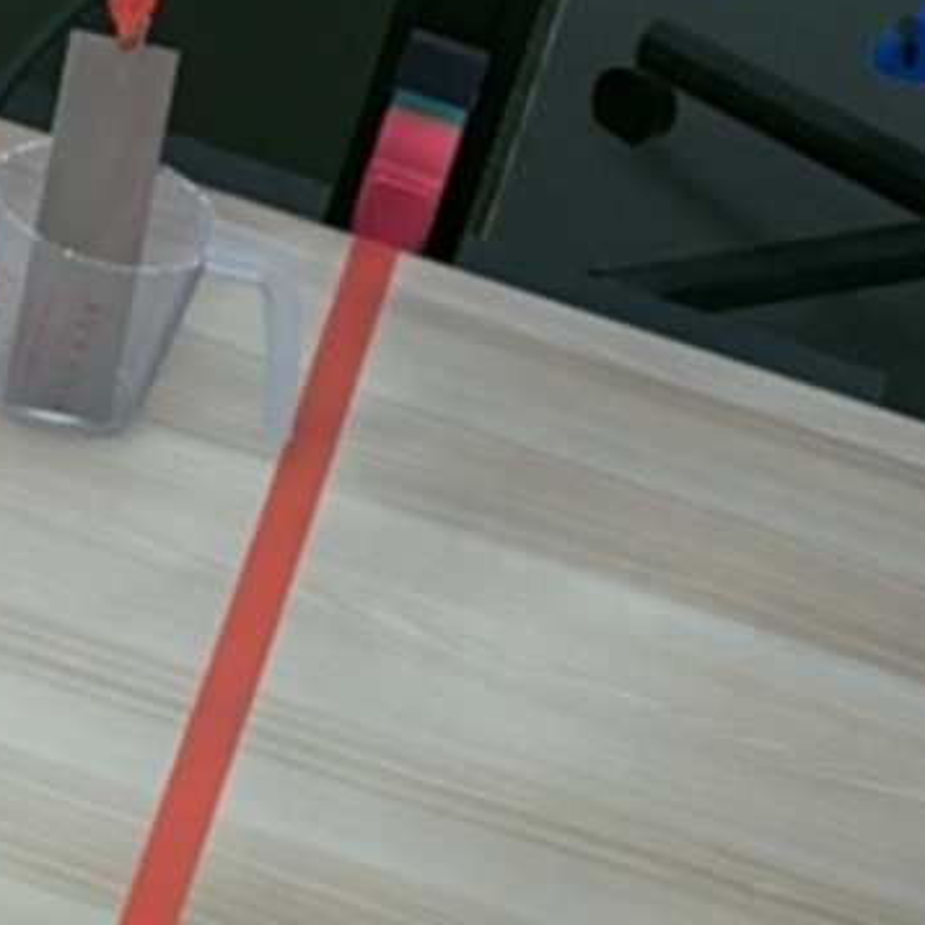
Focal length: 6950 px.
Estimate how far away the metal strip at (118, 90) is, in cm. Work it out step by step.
Real span ≈ 4.4 cm
Edge pixels: (62, 79), (170, 100)
Span in the image = √((170 − 62)² + (100 − 79)²) = 110 px
Distance = focal length × real span ÷ span in the image = 6950 × 4.4 ÷ 110 = 278.0 cm
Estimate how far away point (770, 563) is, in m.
2.78
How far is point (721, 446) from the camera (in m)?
2.85
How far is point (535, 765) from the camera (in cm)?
260.9
